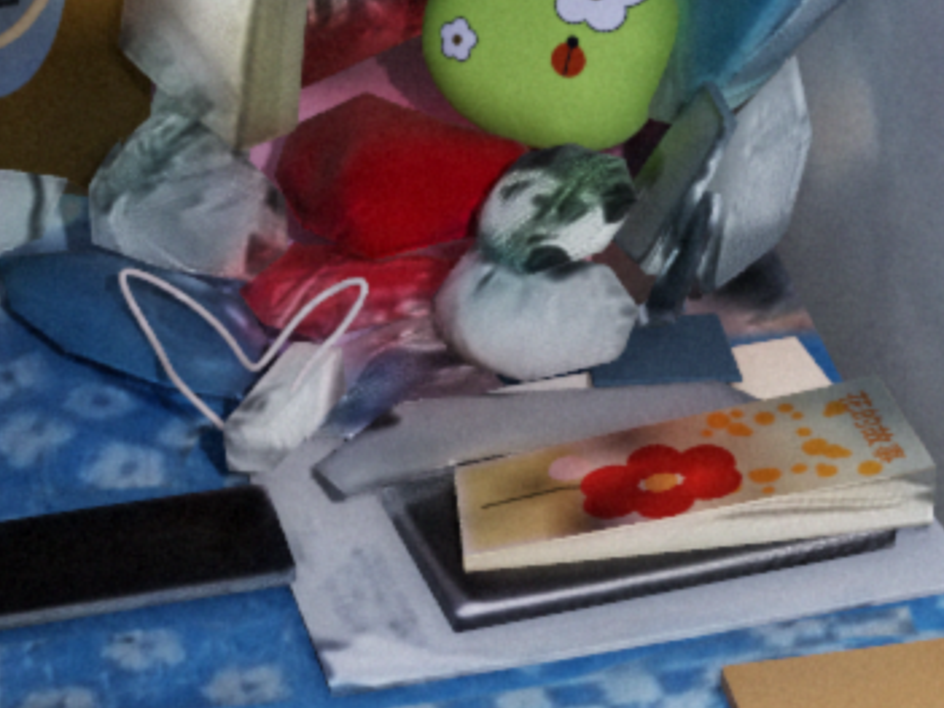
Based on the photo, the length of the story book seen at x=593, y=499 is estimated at 20 cm.
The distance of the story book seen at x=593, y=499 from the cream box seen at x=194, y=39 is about 35 cm.
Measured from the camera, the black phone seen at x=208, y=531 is 126 cm away.
